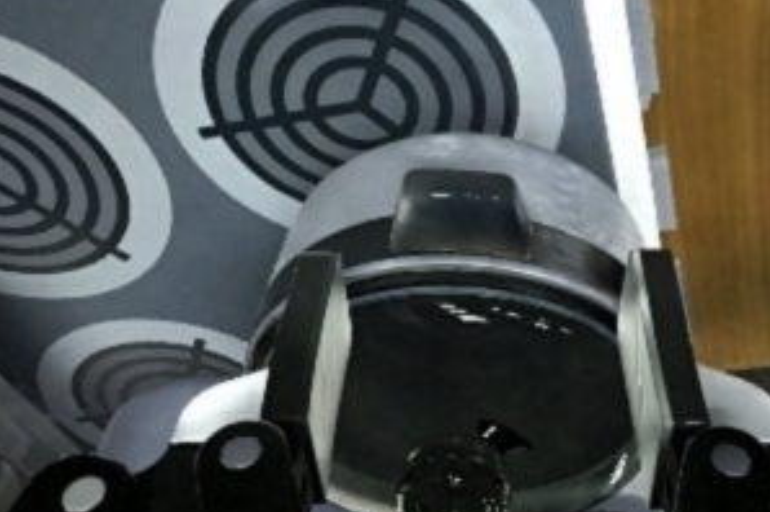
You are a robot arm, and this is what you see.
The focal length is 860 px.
Input: Depth reading at the grey pot at column 499, row 200? Give it in cm.
Output: 19.8cm
Input: How far to go forward till I'm level with the spot at column 461, row 236? Give it in cm.
Output: 4.4cm
Input: Is the spot at column 363, row 288 left or right of the robot hand?
Output: left
Input: What distance is the spot at column 363, row 288 from the camera at? Give it in cm.
Output: 21.1cm
Input: Does the direction the gripper faces take it within 1cm of the spot at column 461, row 236? Return a boolean.
Output: false
